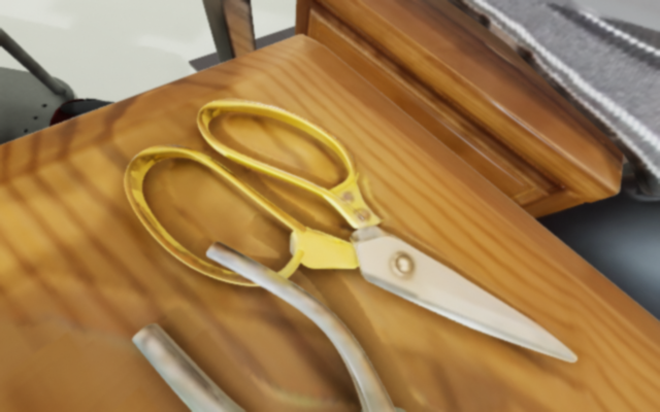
distance the gold handled scissors at (501, 321) and the pliers at (348, 347)
Use inches. Return JSON. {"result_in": 3.3}
I'd like the distance from the camera to the gold handled scissors at (501, 321). Use inches. Return JSON. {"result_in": 4.1}
What is the true 3D distance from point (630, 229) to point (582, 222), in inches? Return JSON. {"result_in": 1.2}
Where along the depth axis is the pliers at (348, 347), counting from the camera, in inches? Return JSON. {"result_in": 3.1}
How far apart, point to point, are point (637, 84) and point (190, 371), in inches? Return JSON. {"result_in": 12.8}
Point (505, 21) is how far from the camera, in inches? Return JSON. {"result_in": 7.0}
